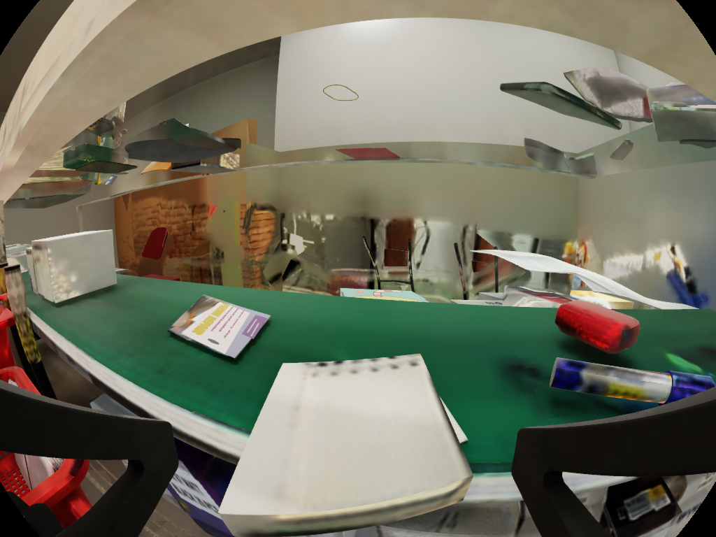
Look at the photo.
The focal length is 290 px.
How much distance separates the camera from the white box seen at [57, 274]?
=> 17.7cm
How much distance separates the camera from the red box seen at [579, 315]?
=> 12.6cm
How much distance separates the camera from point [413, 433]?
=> 7.3cm
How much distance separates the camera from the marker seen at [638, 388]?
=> 6.7cm
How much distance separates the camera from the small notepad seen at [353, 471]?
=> 5.9cm
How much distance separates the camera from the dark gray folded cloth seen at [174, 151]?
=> 34.7cm
